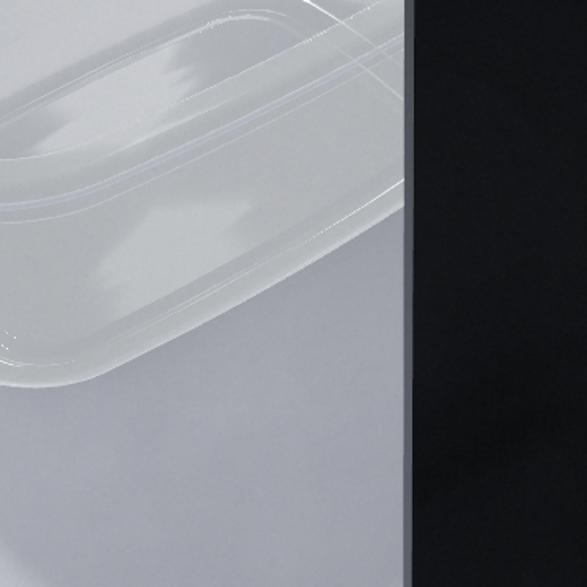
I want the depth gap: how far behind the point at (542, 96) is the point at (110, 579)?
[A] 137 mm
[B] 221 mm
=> B
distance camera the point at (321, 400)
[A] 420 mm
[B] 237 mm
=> A
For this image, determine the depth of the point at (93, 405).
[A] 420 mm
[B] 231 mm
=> A
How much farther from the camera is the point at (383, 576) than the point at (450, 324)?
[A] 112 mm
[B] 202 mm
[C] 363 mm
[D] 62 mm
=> B
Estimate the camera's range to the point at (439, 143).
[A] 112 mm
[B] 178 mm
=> B
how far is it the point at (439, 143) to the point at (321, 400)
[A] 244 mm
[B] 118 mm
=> A
